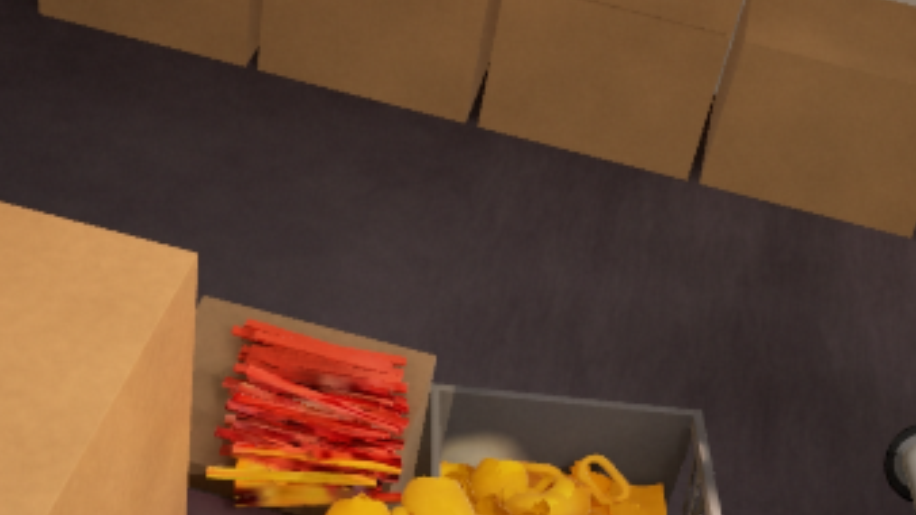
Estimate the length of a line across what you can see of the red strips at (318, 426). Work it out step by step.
Physical span ≈ 21.4 cm
Opposite edges: (228, 410), (403, 441)
Span in the image = sqrt((403 - 228)^2 + (441 - 410)^2) = 178 px
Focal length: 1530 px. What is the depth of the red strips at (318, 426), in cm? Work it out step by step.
Distance from the camera = focal length * physical span / span in the image = 1530 * 21.4 / 178 = 183.9 cm
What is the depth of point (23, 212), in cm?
154.5
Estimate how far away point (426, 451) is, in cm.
217.5
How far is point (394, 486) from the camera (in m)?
1.930
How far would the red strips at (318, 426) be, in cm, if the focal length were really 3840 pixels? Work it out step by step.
Distance from the camera = focal length * physical span / span in the image = 3840 * 21.4 / 178 = 461.7 cm
